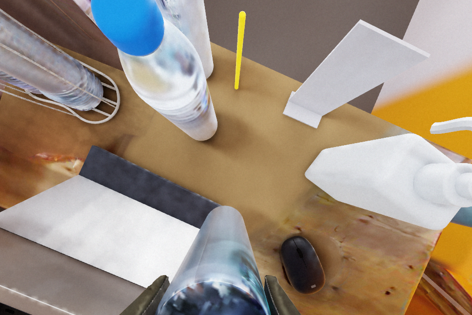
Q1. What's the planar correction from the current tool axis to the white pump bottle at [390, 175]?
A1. right by 141 millimeters, up by 29 millimeters

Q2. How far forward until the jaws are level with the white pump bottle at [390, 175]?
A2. 77 millimeters

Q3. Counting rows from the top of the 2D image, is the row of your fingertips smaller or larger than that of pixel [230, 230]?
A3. larger

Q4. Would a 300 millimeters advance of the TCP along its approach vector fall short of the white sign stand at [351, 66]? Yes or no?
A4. no

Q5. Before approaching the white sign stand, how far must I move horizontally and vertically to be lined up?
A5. right by 126 millimeters, up by 124 millimeters

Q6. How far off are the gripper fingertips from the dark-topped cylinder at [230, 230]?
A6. 35 millimeters

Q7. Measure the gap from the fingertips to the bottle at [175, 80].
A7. 119 millimeters

